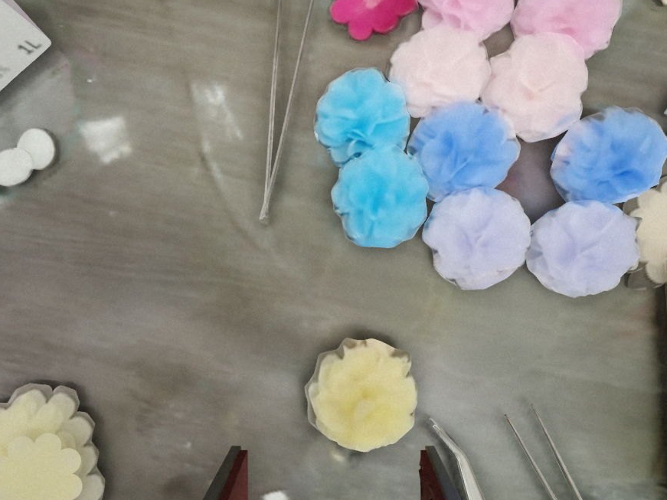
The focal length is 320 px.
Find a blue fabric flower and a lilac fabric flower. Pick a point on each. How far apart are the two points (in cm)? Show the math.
Blue fabric flower: pixel (396, 200), depth ≈ 15.3 cm
Lilac fabric flower: pixel (605, 241), depth ≈ 14.7 cm
Difference across the image ≈ 9.8 cm
Depth difference = 15.3 - 14.7 = 0.6 cm
Distance = sqrt(difference across the image^2 + depth difference^2) = sqrt(9.8^2 + 0.6^2) = 9.8 cm
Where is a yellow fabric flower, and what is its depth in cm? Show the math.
Location: (347, 410)
Edges: (305, 394), (417, 394)
Size in pixels = 417 - 305 = 112 px
True size ≈ 5.2 cm
Depth = focal length * true size / size in pixels = 320 * 5.2 / 112 = 14.9 cm
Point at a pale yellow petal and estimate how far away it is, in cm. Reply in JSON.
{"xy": [40, 456], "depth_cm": 14.4}
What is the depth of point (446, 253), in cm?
15.7
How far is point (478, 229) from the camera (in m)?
0.151
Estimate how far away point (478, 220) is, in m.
0.151
